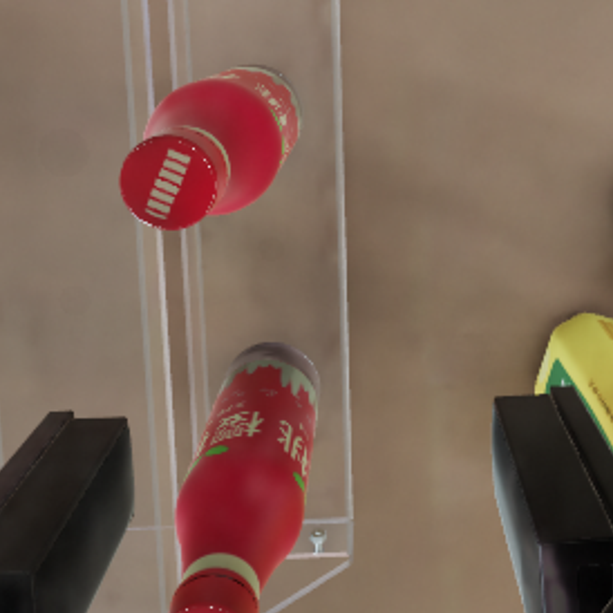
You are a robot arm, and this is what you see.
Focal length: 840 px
distance from camera to the spot at pixel x=155, y=168?
Options: 235 millimeters | 495 millimeters | 1044 millimeters
235 millimeters
Can you tell me whether the spot at pixel x=68, y=437 or the spot at pixel x=410, y=593 is closer to the camera?
Options: the spot at pixel x=68, y=437 | the spot at pixel x=410, y=593
the spot at pixel x=68, y=437
Check: the spot at pixel x=397, y=36 nearer than 170 millimeters to camera?
Options: No | Yes
No
What's the z-distance of the spot at pixel x=415, y=14 from the camera?
Options: 142 millimeters | 395 millimeters | 85 millimeters | 236 millimeters
395 millimeters
The spot at pixel x=195, y=175 or the spot at pixel x=90, y=430: which one is farther away from the camera?
Options: the spot at pixel x=90, y=430 | the spot at pixel x=195, y=175
the spot at pixel x=195, y=175
